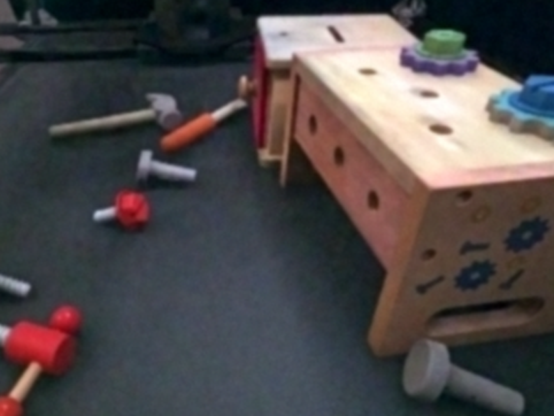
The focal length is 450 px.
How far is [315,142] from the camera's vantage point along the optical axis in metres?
0.366

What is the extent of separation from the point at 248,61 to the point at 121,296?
0.538m

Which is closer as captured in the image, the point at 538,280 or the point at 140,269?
the point at 538,280

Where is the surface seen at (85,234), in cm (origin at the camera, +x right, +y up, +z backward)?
(-16.8, -2.3, -36.5)

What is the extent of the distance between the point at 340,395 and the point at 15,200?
335 mm

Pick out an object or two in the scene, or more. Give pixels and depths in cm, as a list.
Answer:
- wooden bench (399, 147): 25.5 cm
- orange handled screwdriver (172, 142): 47.2 cm
- grey bolt (423, 369): 26.3 cm

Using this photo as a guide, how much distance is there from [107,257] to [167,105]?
9.82 inches

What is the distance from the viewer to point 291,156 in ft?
1.394

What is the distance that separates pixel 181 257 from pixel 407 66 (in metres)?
0.225

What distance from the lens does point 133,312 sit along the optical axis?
30.4 centimetres

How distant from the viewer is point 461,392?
269 mm

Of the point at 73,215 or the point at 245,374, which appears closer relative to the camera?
the point at 245,374

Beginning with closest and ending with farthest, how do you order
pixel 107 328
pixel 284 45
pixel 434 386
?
pixel 434 386 < pixel 107 328 < pixel 284 45

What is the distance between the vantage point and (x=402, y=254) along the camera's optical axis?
0.253m

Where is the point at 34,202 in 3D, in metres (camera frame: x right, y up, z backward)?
(-0.234, 0.005, -0.395)

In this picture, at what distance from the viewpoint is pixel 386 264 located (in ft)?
0.919

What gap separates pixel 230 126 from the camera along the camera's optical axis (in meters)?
0.550

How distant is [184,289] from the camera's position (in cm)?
32.7
